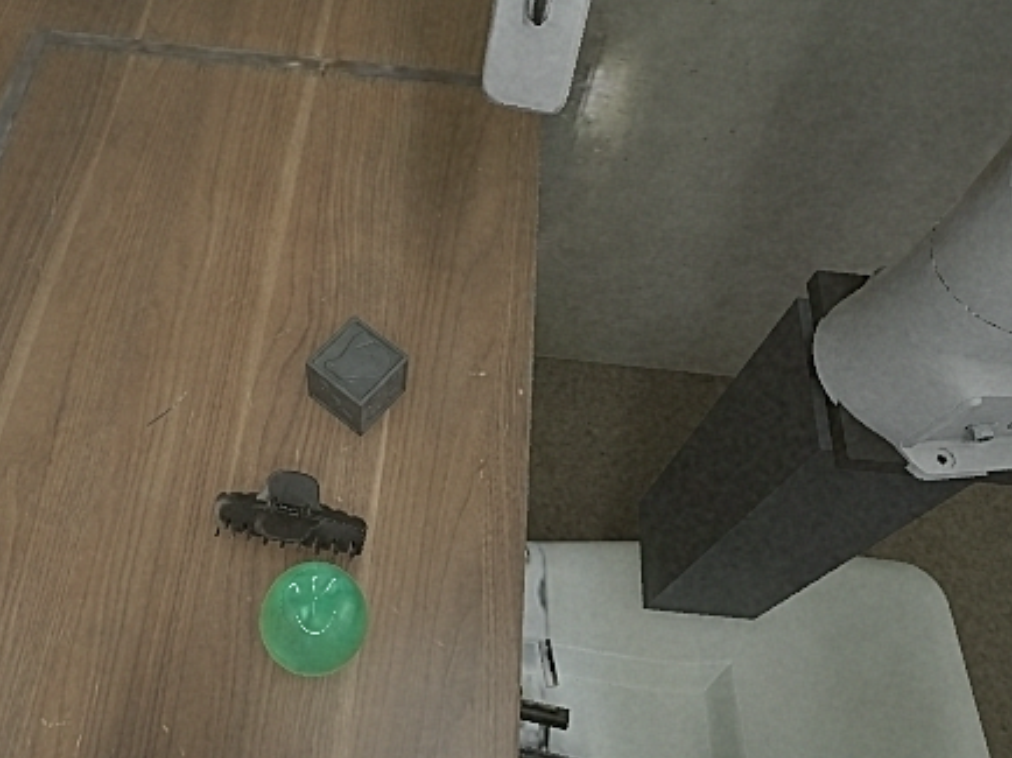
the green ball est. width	6.7 cm
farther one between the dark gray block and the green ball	The dark gray block
